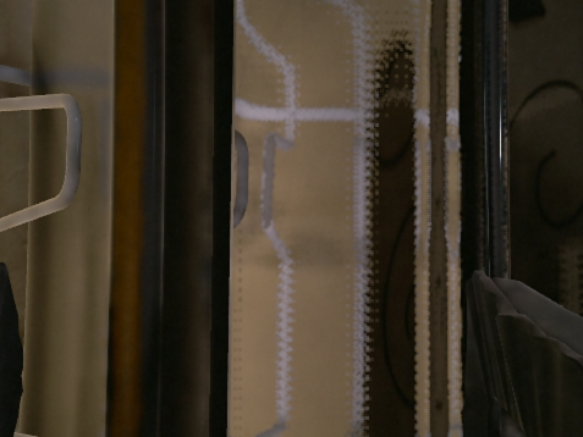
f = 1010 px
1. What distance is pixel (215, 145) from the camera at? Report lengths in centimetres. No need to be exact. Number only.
13
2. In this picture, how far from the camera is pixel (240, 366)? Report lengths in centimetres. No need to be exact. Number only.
27
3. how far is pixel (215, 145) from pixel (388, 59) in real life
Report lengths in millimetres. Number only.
59
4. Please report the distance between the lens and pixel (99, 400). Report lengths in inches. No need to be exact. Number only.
8
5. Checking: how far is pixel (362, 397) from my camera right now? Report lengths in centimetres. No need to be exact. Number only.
18
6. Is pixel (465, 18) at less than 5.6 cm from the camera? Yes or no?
no
